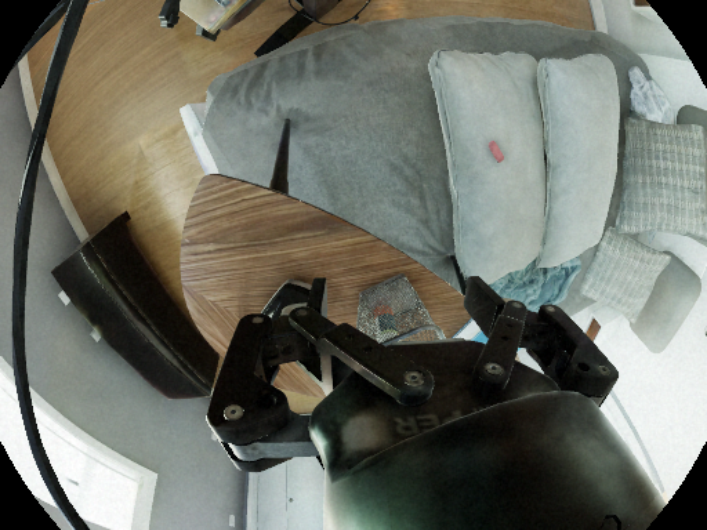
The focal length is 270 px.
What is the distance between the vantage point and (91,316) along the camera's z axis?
1003 millimetres

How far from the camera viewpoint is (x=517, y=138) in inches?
20.74

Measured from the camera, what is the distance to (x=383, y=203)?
0.831m

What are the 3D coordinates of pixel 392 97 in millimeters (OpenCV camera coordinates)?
(102, -436, 609)

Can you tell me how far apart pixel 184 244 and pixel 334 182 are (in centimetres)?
54.0

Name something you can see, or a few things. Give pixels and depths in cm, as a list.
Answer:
- patterned pillow (637, 272): 81.7 cm
- grey pillow (576, 82): 36.4 cm
- wire mesh container (394, 280): 33.8 cm

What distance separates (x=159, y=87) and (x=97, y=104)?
45.1cm

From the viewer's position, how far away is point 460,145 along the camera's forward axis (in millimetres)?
584

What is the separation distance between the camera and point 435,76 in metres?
0.513

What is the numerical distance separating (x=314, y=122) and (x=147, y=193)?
1126 millimetres

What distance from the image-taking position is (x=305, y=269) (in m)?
0.330

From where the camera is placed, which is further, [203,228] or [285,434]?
[203,228]

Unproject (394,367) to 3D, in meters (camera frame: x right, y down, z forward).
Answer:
(0.012, 0.029, 0.073)

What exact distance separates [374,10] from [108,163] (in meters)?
1.558

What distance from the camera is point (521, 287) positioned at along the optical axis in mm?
965

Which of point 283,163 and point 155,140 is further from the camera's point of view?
point 155,140

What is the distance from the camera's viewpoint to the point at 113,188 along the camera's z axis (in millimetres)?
1078
